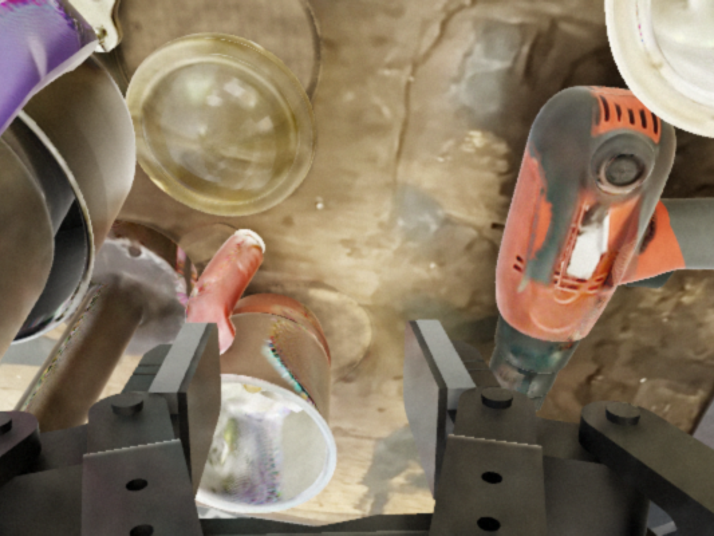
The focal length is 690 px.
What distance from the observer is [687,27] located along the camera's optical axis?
302 mm

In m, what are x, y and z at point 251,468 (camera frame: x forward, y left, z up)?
(0.450, 0.069, -0.130)

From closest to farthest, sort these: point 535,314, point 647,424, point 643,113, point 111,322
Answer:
point 647,424 < point 643,113 < point 535,314 < point 111,322

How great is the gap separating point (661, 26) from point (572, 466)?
0.255m

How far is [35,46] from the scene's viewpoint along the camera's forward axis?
0.200m

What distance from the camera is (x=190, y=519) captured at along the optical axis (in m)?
0.074

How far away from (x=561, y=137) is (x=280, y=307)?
203 mm

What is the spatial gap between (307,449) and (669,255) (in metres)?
0.244

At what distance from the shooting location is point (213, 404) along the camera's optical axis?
0.146 metres

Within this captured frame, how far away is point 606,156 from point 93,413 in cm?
27.9

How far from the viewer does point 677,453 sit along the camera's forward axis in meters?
0.098

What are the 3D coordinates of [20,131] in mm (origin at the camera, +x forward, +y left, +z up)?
(275, 135, 54)

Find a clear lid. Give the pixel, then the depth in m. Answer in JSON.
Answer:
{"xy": [245, 137], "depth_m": 0.379}

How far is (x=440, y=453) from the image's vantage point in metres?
0.123

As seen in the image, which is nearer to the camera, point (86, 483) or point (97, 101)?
point (86, 483)

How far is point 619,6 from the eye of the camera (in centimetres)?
25.1

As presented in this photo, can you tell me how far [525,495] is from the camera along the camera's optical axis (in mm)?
80

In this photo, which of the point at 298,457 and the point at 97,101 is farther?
the point at 298,457
